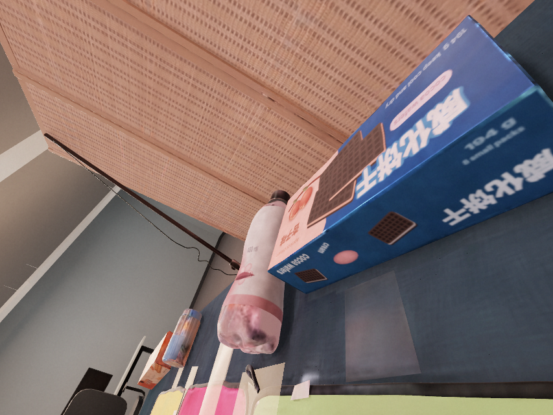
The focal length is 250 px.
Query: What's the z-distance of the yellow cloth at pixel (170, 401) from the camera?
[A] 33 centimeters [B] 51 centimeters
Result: [B] 51 centimeters
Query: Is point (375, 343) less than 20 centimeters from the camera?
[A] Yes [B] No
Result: [A] Yes
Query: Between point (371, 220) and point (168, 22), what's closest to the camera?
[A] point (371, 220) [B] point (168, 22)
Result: [A] point (371, 220)
